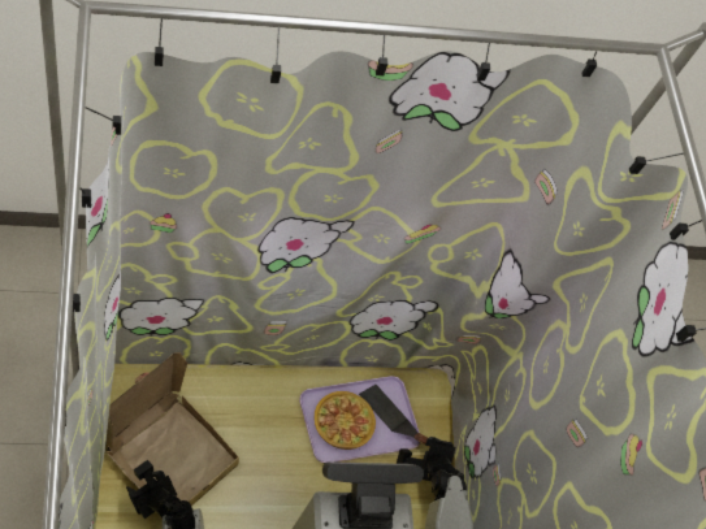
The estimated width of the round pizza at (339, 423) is 0.17 m.
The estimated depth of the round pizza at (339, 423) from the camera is 2.53 m.
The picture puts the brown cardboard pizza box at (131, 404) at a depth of 2.33 m.
